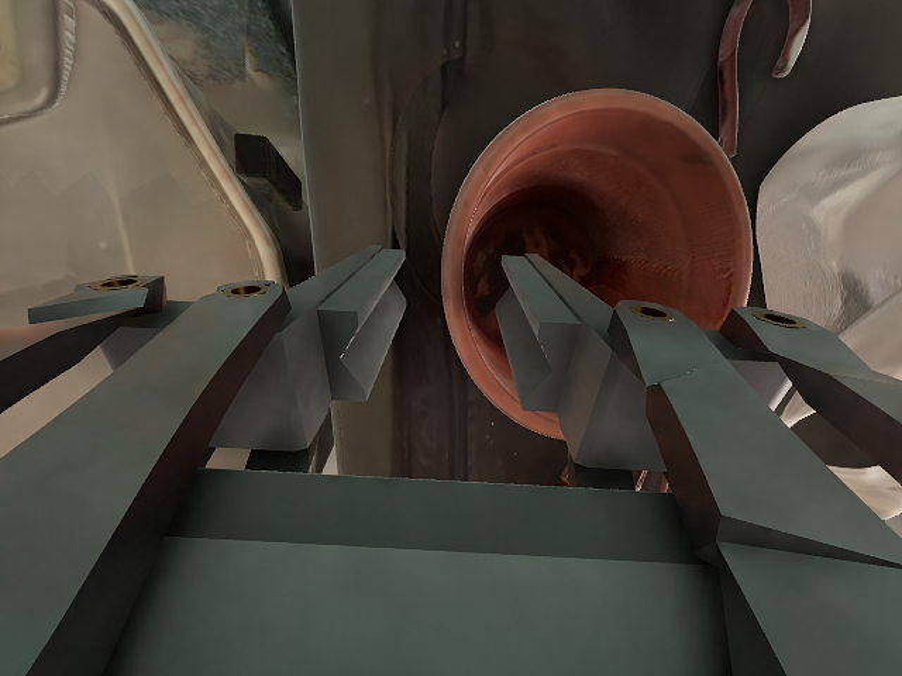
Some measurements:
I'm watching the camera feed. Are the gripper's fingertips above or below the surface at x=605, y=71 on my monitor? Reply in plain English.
In the 2D image, the gripper's fingertips are below the surface at x=605, y=71.
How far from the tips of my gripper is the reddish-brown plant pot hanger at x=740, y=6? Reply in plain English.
The separation between the fingertips and the reddish-brown plant pot hanger at x=740, y=6 measures 22.2 cm.
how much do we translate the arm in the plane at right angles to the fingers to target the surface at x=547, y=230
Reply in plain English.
The gripper is lined up with the surface at x=547, y=230 once it moves 5.3 cm right and 0.8 cm up.
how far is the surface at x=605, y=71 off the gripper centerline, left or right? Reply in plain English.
The horizontal offset in the image from the tool tip to the surface at x=605, y=71 is 8.1 cm right.
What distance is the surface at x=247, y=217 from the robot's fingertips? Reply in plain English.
The distance from the fingertips to the surface at x=247, y=217 is 17.8 cm.
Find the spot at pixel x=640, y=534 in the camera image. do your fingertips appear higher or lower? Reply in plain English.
In the camera image, the fingertips appear higher than the spot at pixel x=640, y=534.
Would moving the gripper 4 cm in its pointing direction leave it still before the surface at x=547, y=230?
yes
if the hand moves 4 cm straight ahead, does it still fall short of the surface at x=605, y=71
yes
